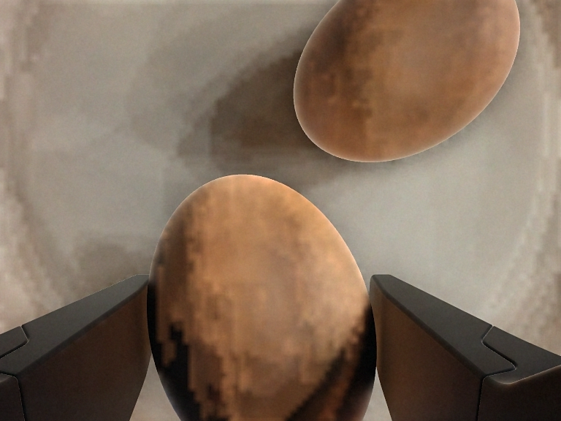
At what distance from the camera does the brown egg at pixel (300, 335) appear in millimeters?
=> 89 mm
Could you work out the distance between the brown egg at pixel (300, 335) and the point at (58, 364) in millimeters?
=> 36 mm
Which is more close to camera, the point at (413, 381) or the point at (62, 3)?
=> the point at (413, 381)
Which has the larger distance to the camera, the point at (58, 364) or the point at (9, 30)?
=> the point at (9, 30)
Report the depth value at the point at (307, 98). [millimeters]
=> 127 mm
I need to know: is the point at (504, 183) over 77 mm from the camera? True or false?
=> true
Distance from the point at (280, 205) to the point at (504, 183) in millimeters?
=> 89 mm
